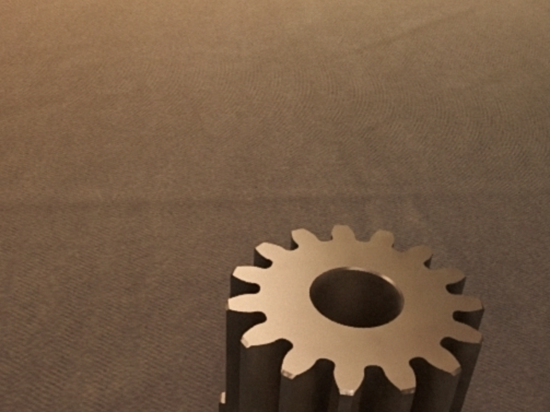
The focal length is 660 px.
**Question:** I want to know how far pixel (357,154) is from the silver gear @ (335,385).
**Answer:** 7 in

**Question:** I want to know how far pixel (411,127) is from pixel (56,247).
**Answer:** 6 in

**Question:** I want to know how far pixel (303,268) is from pixel (57,212).
**Answer:** 5 in

**Question:** I want to know how far pixel (390,192) is from pixel (113,231).
**Answer:** 4 in

**Question:** How far is the silver gear @ (335,385) from me, looking through this camera?
**Answer:** About 4 in from the camera.

**Question:** Nearer to camera: pixel (56,247), or pixel (390,192)?
**Answer:** pixel (56,247)

